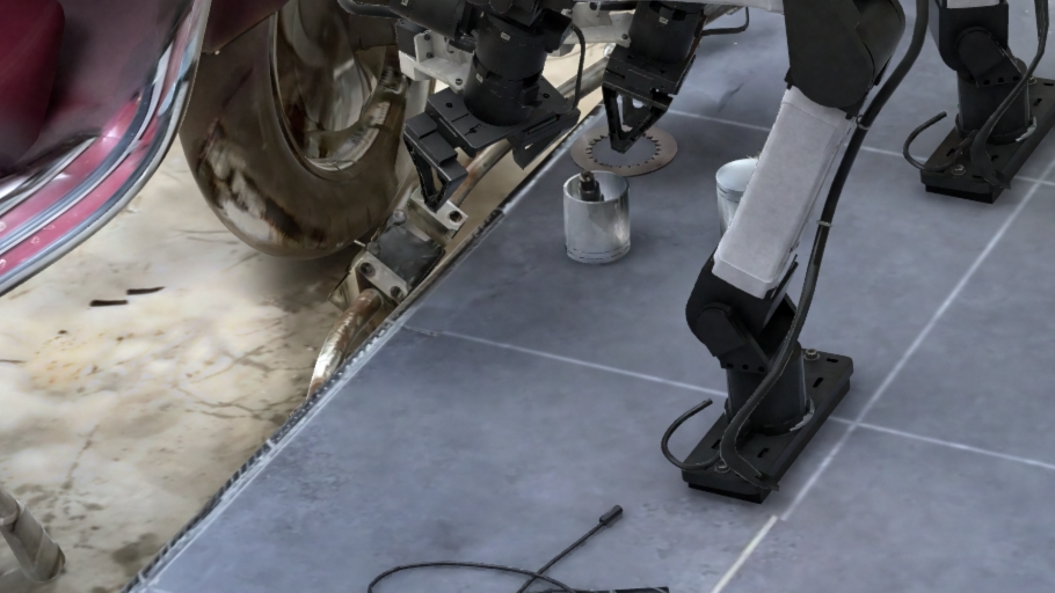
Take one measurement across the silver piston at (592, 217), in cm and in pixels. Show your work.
Actual size ≈ 5.6 cm
Opposite edges: (564, 217), (629, 217)
Size in pixels = 629 − 564 = 65 px
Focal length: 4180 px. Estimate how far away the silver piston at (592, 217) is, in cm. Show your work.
Distance = focal length × actual size / size in pixels = 4180 × 5.6 / 65 = 360.1 cm
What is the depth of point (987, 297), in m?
3.54
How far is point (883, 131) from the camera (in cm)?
379.8
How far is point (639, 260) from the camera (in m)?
3.63
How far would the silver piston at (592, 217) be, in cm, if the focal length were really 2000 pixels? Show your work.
Distance = focal length × actual size / size in pixels = 2000 × 5.6 / 65 = 172.3 cm
